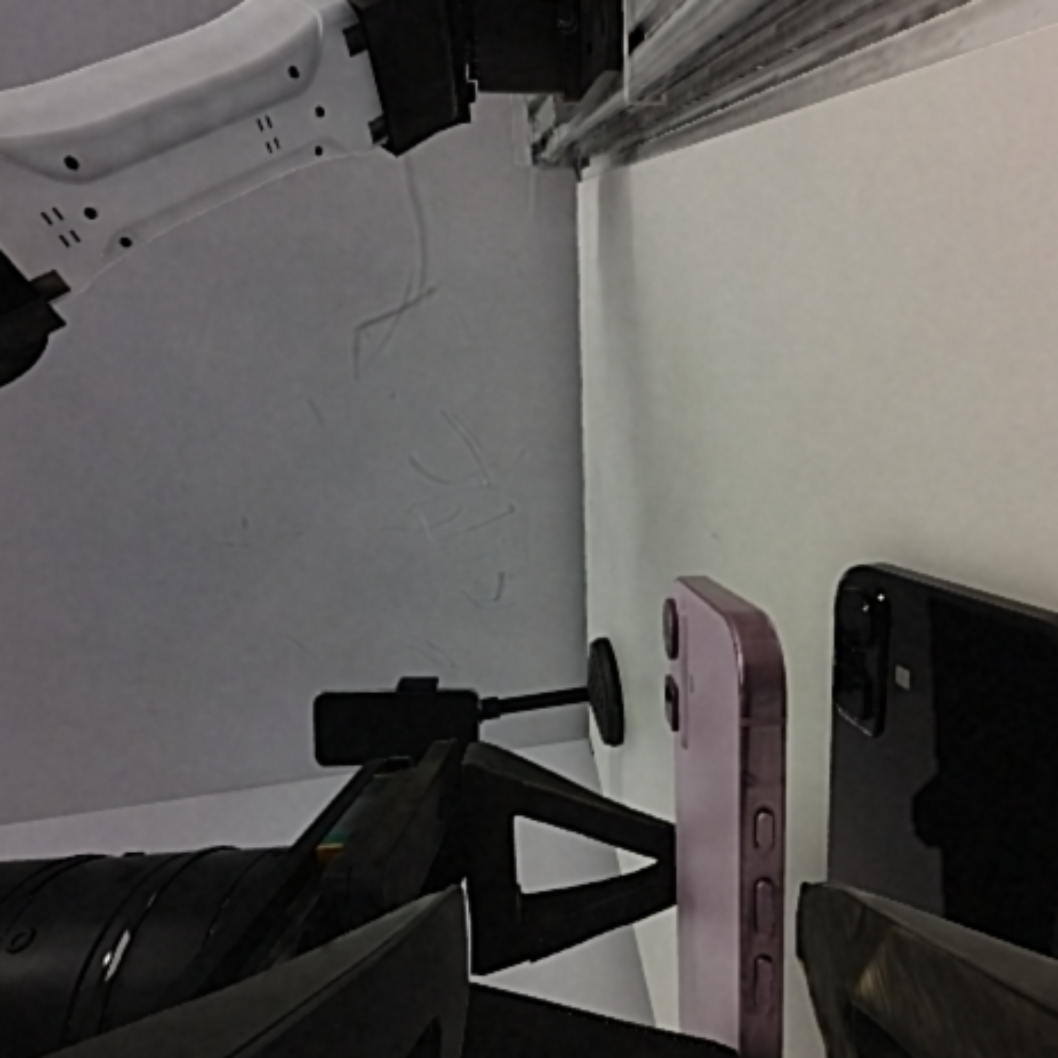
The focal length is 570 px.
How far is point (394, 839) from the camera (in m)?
0.128
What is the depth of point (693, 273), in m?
0.253
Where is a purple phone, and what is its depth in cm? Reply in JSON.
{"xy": [746, 974], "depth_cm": 9.5}
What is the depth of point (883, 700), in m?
0.138
